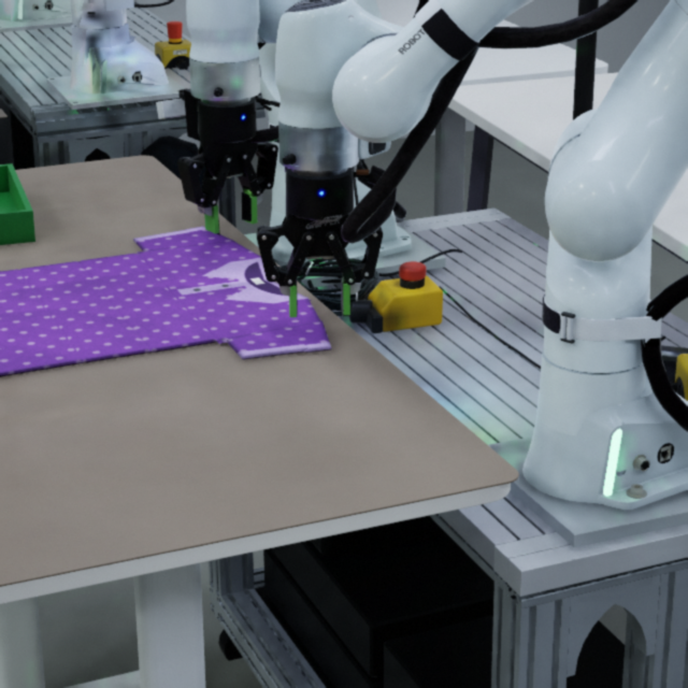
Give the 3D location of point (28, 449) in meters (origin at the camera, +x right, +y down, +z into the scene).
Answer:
(-0.308, 0.103, 1.620)

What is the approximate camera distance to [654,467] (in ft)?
5.860

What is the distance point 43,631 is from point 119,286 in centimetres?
109.5

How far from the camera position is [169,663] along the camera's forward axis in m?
1.663

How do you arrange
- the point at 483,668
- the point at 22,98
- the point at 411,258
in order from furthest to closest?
1. the point at 22,98
2. the point at 411,258
3. the point at 483,668

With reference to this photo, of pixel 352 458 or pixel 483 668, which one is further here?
pixel 483 668

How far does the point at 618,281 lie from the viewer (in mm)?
1705

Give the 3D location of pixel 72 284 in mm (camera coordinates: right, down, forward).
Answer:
(-332, -73, 2033)

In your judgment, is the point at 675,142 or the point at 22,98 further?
the point at 22,98

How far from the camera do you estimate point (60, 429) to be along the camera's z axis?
166.2 cm

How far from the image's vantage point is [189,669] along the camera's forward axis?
1.675 m

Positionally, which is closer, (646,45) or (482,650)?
(646,45)

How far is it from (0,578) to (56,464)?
21.3 centimetres

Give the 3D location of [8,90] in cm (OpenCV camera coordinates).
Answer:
(-72.2, -54.4, 357.0)

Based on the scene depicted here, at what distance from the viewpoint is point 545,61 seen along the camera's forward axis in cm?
357.5

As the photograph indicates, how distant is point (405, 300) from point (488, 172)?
828 millimetres

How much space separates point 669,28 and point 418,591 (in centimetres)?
107.3

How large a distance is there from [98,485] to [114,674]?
4.352 feet

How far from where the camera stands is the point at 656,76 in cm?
160.1

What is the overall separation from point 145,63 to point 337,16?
1.762m

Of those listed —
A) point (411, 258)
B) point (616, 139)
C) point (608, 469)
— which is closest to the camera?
point (616, 139)

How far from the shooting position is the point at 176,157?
337.9cm

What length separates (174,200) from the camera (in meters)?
2.363
